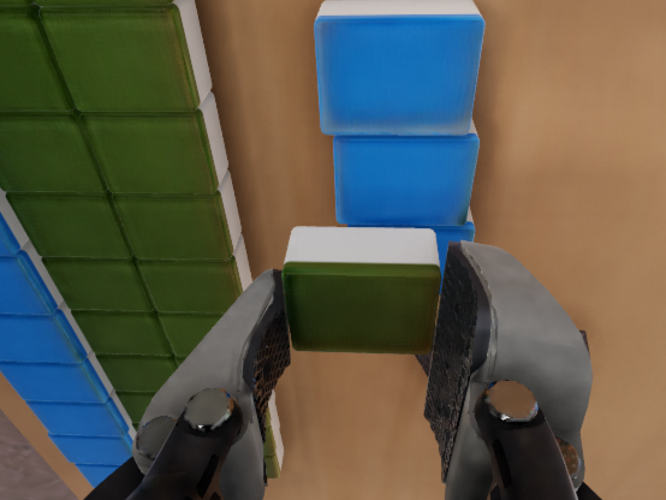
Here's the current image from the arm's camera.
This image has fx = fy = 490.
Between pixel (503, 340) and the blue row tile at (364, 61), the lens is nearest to pixel (503, 340).
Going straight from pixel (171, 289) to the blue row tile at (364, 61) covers 11.5 cm.
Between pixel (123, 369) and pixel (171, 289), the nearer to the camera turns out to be pixel (171, 289).
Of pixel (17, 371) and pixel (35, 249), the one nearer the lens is pixel (35, 249).
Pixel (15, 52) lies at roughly 13.5 cm from the camera.
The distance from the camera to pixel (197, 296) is 19.2 cm.
